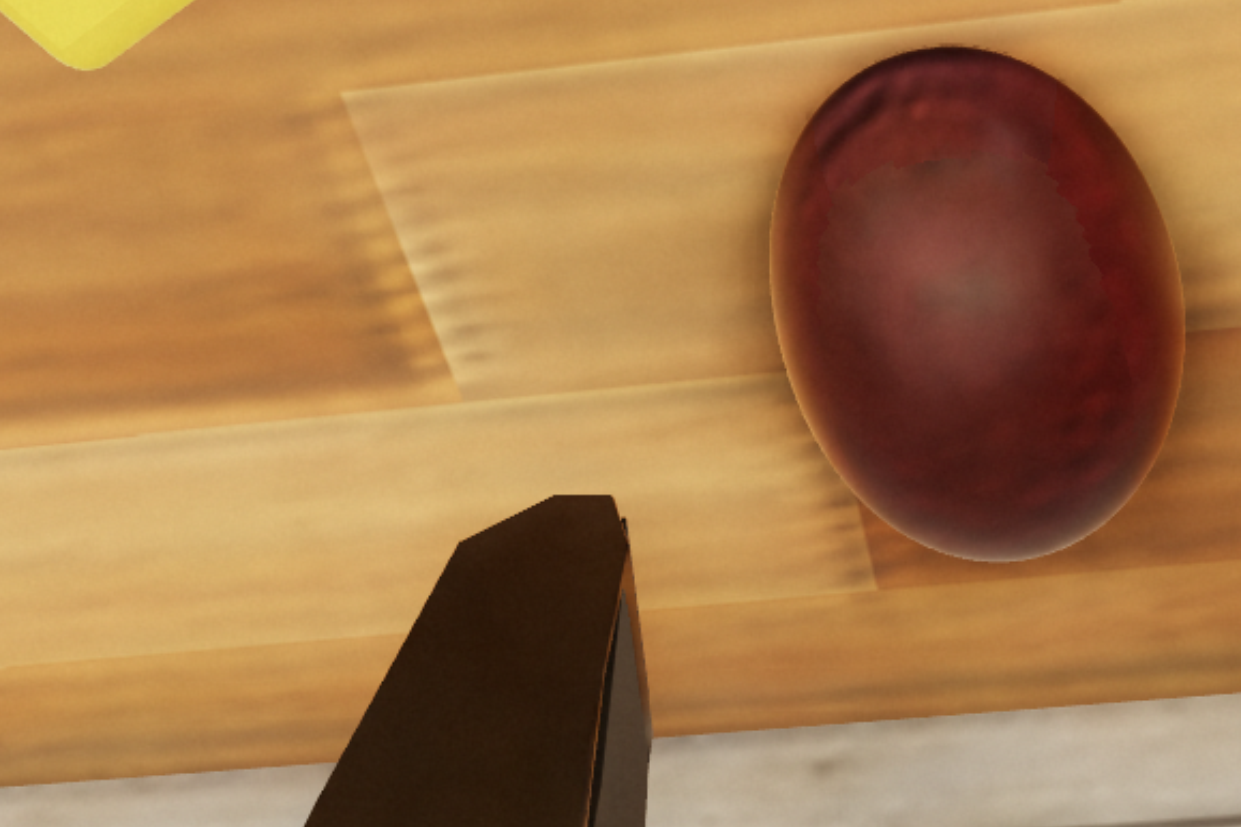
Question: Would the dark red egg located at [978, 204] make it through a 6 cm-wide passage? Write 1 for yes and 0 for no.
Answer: 1

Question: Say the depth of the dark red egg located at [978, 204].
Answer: Roughly 15.1 cm from the viewpoint.

